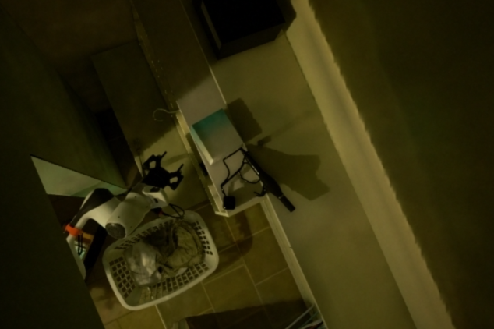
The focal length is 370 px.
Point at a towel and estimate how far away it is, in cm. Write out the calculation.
Pixel: (178, 259)
Edges: (169, 228), (184, 271)
Apparent size = √((184 - 169)² + (271 - 228)²) = 46 px
True size ≈ 27.8 cm
Depth = focal length × true size / apparent size = 370 × 27.8 / 46 = 223.6 cm
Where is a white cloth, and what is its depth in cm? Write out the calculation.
Pixel: (142, 260)
Edges: (137, 265), (155, 247)
Apparent size = √((155 - 137)² + (265 - 247)²) = 25 px
True size ≈ 15.0 cm
Depth = focal length × true size / apparent size = 370 × 15.0 / 25 = 222.0 cm
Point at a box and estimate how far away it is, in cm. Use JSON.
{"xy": [214, 136], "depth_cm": 113.4}
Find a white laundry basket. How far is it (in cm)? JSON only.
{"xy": [132, 303], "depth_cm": 203.8}
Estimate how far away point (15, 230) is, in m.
0.525
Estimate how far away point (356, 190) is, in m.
1.230
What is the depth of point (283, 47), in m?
1.234
